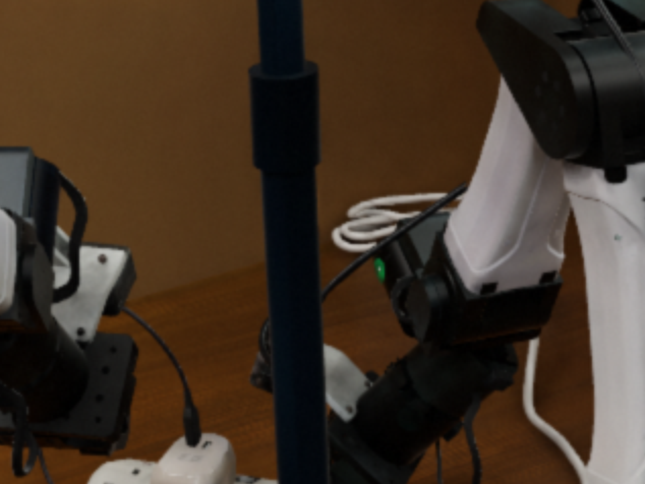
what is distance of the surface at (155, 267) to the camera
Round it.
6 ft or so.
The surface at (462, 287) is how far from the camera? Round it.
Depth: 5 ft.
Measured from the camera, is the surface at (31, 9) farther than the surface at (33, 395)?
yes
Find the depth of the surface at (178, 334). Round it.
Looks like 6 ft.
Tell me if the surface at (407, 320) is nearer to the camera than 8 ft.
yes
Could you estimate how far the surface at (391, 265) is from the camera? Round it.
I'd estimate 5 ft.
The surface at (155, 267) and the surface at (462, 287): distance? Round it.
I'd say 2 ft.
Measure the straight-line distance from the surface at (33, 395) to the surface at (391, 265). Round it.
1 ft or so.
